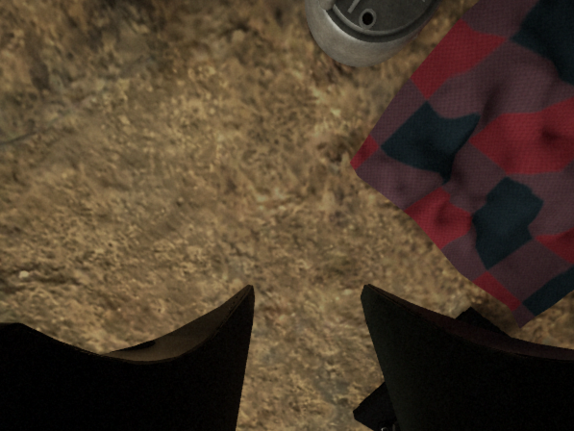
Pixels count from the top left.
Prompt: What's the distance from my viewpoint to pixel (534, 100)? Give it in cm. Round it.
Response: Estimated at 22 cm.

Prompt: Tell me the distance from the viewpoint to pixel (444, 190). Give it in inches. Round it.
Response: Depth: 10 in.

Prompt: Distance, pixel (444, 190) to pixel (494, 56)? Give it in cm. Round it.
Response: About 12 cm, straight-line.

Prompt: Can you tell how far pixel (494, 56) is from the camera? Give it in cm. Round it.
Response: 21 cm from the camera.

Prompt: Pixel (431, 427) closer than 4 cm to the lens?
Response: no

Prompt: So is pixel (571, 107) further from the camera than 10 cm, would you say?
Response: yes

